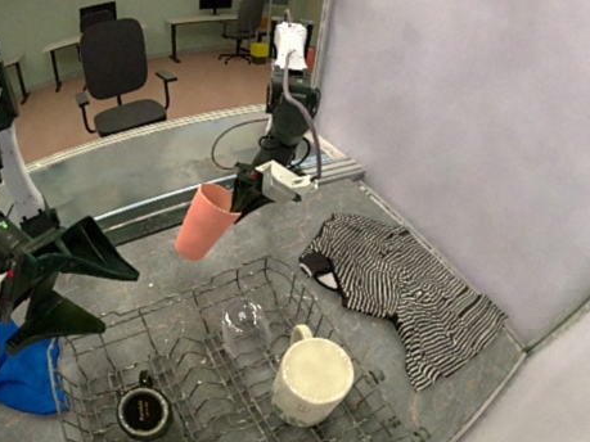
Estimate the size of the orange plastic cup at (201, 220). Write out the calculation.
Real size: about 14.3 cm
Edge pixels: (177, 250), (227, 191)
Size in pixels = sqrt((227 - 177)^2 + (250 - 191)^2) = 77 px
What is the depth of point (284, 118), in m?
0.421
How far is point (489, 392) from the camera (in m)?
0.514
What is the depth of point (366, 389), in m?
0.517
